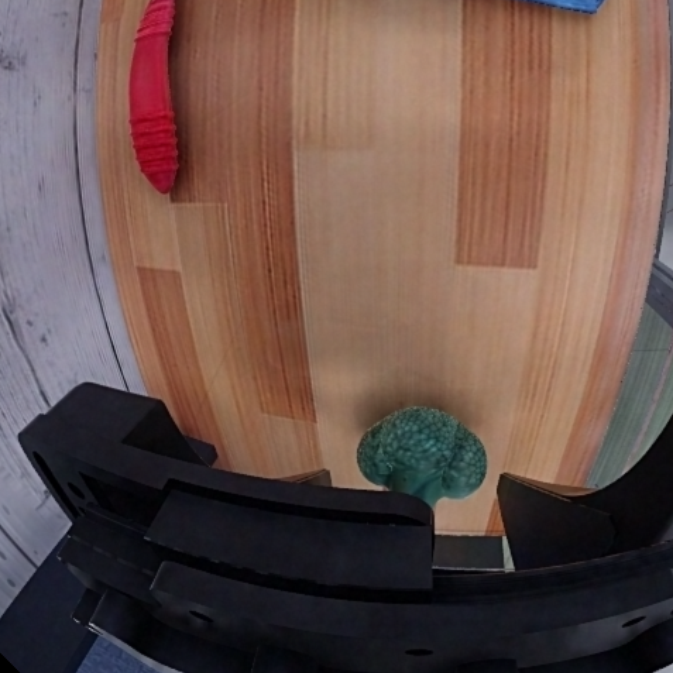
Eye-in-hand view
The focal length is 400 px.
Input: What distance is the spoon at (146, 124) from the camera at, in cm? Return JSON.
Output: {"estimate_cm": 12.6}
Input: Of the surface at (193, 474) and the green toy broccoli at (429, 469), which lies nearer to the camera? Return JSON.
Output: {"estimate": "surface at (193, 474)"}
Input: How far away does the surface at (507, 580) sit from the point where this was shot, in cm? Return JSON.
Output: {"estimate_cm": 3.4}
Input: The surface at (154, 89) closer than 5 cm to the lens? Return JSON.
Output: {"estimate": false}
